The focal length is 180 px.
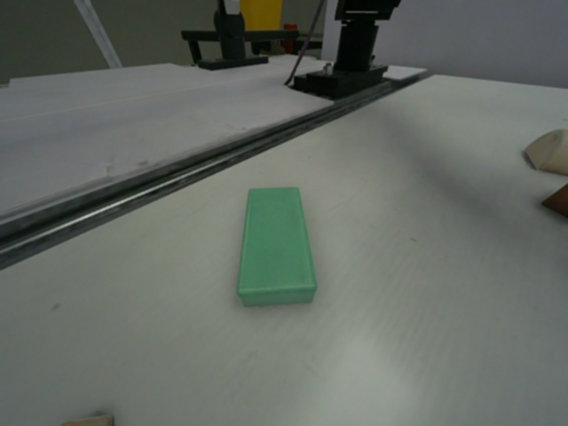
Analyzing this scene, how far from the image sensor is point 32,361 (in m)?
0.063

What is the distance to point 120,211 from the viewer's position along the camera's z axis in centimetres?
13.3

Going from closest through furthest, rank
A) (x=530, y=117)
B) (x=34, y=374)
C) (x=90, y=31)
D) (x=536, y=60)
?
(x=34, y=374)
(x=530, y=117)
(x=536, y=60)
(x=90, y=31)

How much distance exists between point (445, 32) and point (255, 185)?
666 millimetres

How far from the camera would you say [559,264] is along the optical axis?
8.9cm

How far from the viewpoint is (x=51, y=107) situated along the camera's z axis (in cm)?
25.3

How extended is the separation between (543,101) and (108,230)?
573mm

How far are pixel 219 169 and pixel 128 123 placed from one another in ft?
0.465

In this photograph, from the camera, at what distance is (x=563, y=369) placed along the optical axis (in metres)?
0.062

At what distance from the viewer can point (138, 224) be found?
10.7cm

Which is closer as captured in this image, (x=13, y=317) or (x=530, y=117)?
(x=13, y=317)

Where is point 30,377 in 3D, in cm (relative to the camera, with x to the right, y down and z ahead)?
(-8.5, 5.5, 6.1)

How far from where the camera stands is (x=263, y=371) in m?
0.062

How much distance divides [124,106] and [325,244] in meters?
0.344

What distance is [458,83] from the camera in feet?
1.229

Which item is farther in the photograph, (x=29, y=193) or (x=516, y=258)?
(x=29, y=193)

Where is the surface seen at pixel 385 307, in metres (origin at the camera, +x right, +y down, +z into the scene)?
(0.043, 0.040, 0.076)

